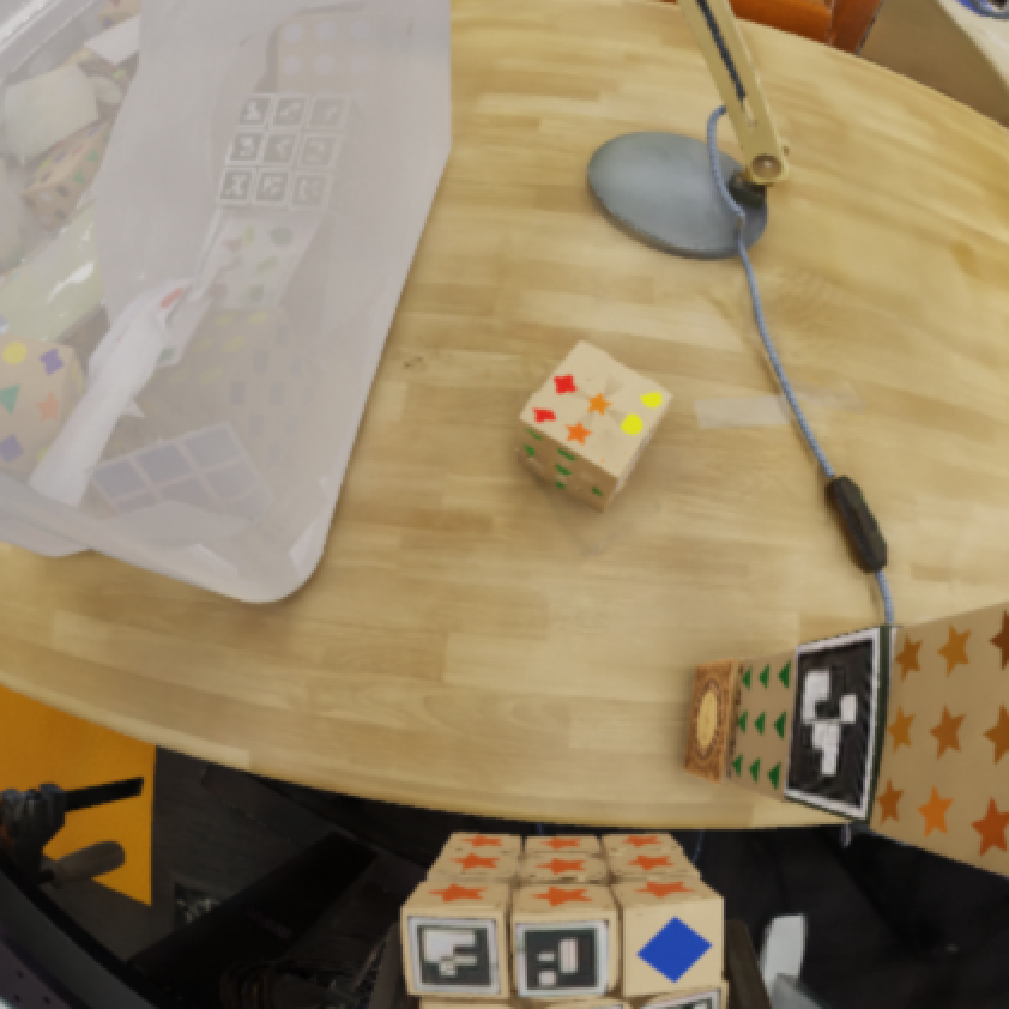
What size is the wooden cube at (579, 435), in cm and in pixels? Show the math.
Real size: about 7.4 cm
Opposite edges: (551, 483), (622, 366)
Size in the image = sqrt((622 - 551)^2 + (483 - 366)^2) = 137 px
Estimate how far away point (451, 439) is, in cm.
32.4
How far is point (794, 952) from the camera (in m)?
0.829
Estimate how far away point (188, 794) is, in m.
0.883
